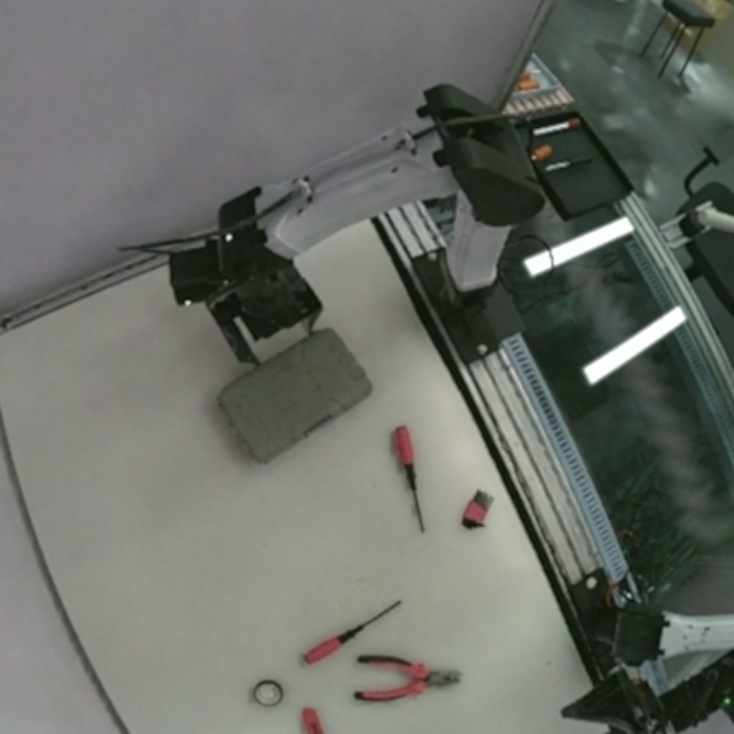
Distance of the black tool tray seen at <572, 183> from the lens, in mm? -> approx. 887 millimeters
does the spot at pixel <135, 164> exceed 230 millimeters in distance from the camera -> yes
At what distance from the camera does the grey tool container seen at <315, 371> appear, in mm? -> approx. 673 millimeters
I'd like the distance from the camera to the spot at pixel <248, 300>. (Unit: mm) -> approx. 546 millimeters
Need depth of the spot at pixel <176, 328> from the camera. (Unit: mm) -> approx. 707 millimeters
